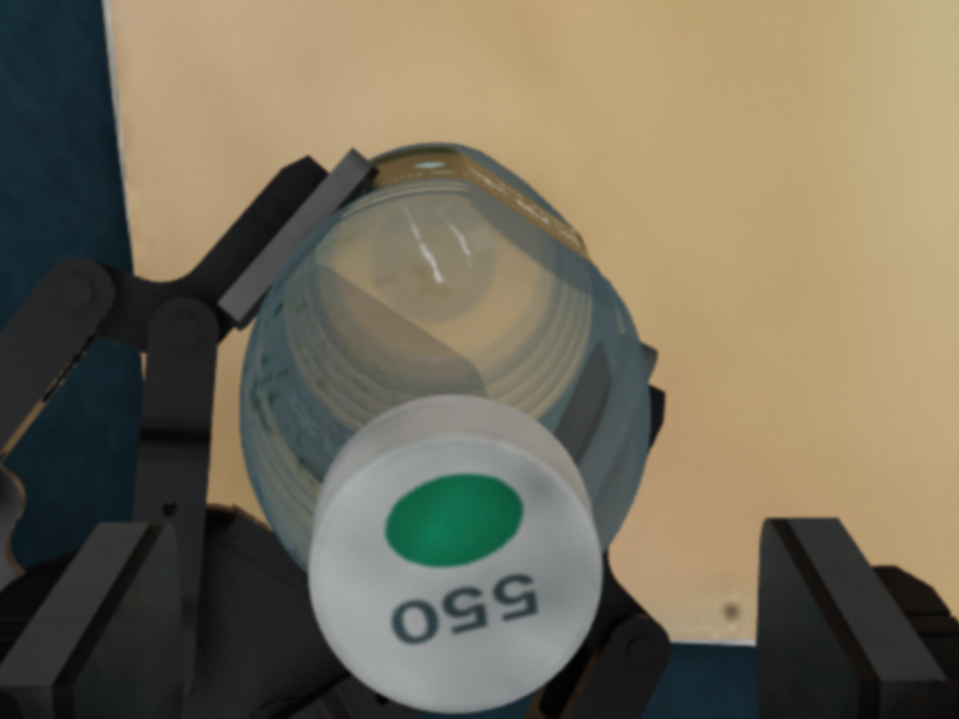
How far are you from the spot at pixel column 508, row 460? Measure from the fingertips. A rough figure will do. Answer: 2 cm
Find the depth of the spot at pixel column 478, row 613. A rough figure will do. Answer: 16 cm
